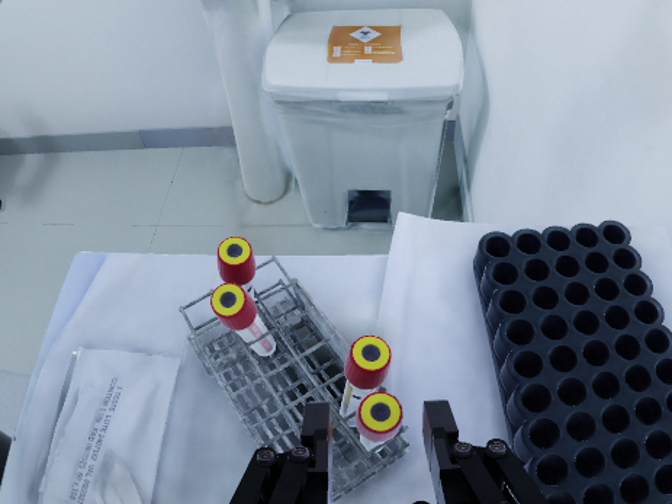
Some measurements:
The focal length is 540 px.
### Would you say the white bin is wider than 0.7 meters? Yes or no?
No.

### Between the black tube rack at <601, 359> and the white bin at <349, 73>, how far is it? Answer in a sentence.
In the real scene, the white bin at <349, 73> and the black tube rack at <601, 359> are separated by 0.802 meters, point to point.

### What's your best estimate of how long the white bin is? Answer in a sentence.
The object referred to as the white bin is roughly 0.496 meters long.

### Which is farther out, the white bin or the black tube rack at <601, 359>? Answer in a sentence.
Comparing the black tube rack at <601, 359> and the white bin, the more distant object is the white bin.

